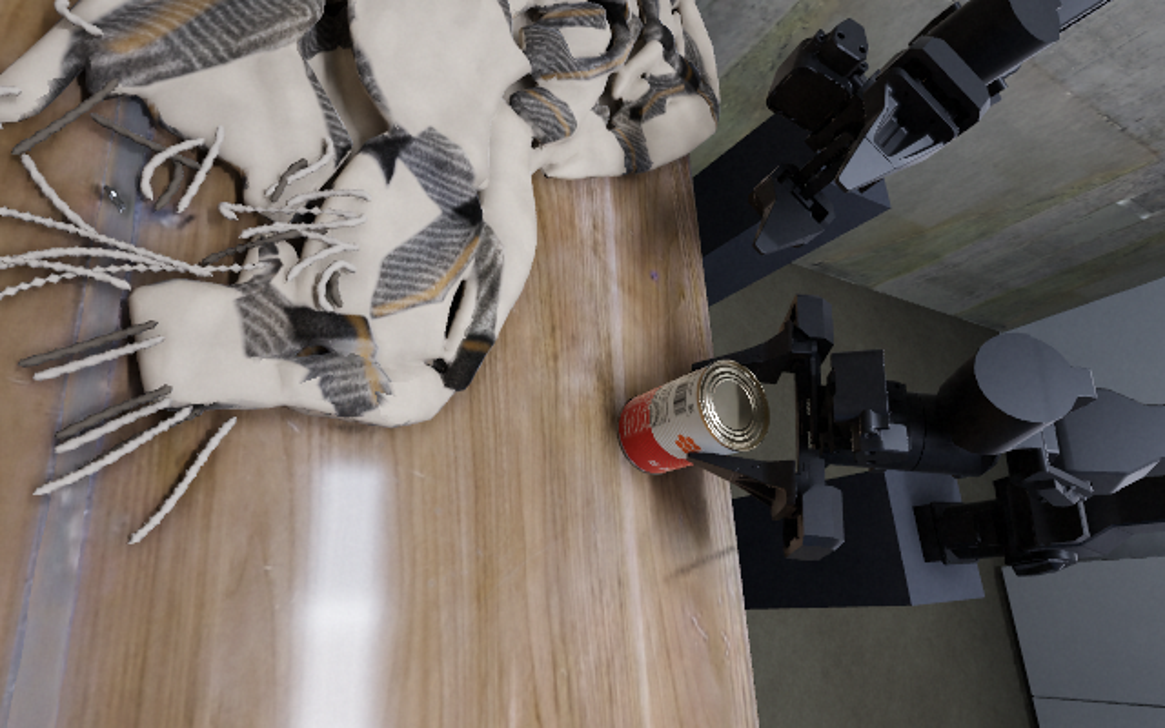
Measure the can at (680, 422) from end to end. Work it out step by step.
True size ≈ 11.8 cm
Edges: (619, 443), (764, 395)
Apparent size = √((764 - 619)² + (443 - 395)²) = 153 px
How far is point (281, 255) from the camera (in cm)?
41.6
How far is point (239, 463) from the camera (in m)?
0.391
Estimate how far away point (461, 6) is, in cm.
51.0
